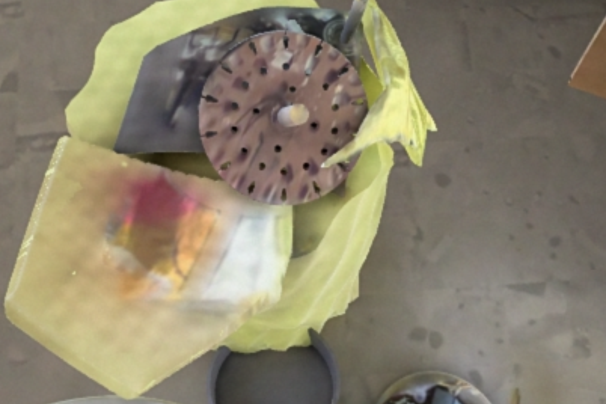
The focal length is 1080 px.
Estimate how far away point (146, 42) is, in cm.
87.7
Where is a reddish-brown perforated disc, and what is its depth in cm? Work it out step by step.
Location: (267, 131)
Endpoints: (267, 203), (297, 31)
Size in pixels = √((297 − 267)² + (203 − 31)²) = 175 px
Physical size ≈ 13.0 cm
Depth = focal length × physical size ÷ size in pixels = 1080 × 13.0 ÷ 175 = 80.2 cm
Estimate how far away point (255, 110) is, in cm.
83.1
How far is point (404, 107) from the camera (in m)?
0.829
